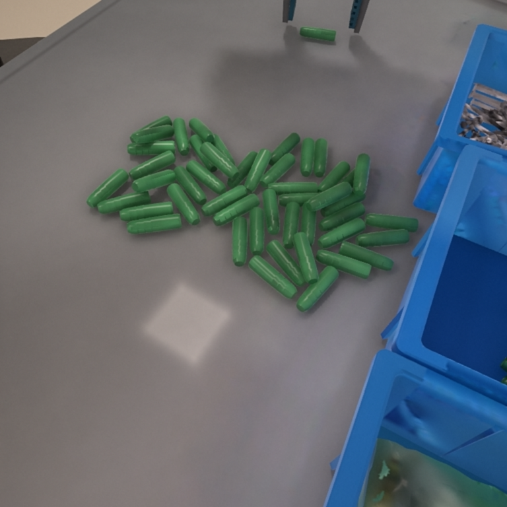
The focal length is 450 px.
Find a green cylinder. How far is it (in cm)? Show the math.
Position in the image: (315, 34)
Edges: (299, 31), (335, 36)
Apparent size = √((335 − 299)² + (36 − 31)²) = 36 px
Physical size ≈ 2.4 cm
Depth = focal length × physical size / apparent size = 450 × 2.4 / 36 = 30.0 cm
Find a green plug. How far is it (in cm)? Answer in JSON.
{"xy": [259, 220], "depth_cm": 20.6}
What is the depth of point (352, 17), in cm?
29.2
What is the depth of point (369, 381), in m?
0.13
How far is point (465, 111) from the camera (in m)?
0.26
